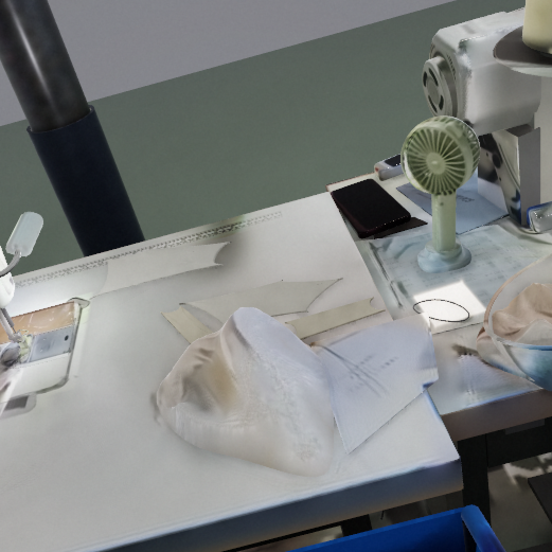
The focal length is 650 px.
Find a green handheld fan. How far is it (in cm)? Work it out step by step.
Location: (428, 167)
Edge pixels: (440, 115), (440, 273)
Size in pixels = 273 − 115 = 158 px
Physical size ≈ 18.9 cm
Depth = focal length × physical size ÷ size in pixels = 650 × 18.9 ÷ 158 = 77.8 cm
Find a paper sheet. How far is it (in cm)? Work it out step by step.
Location: (363, 359)
Edge pixels: (330, 398), (437, 369)
Size in pixels = √((437 − 330)² + (398 − 369)²) = 111 px
Physical size ≈ 10.7 cm
Depth = focal length × physical size ÷ size in pixels = 650 × 10.7 ÷ 111 = 62.7 cm
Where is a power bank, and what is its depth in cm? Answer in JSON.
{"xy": [381, 173], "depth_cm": 101.1}
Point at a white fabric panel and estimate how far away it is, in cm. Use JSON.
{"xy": [137, 264], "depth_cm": 94.5}
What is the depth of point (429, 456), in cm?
55.2
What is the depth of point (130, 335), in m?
0.805
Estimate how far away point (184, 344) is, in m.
0.762
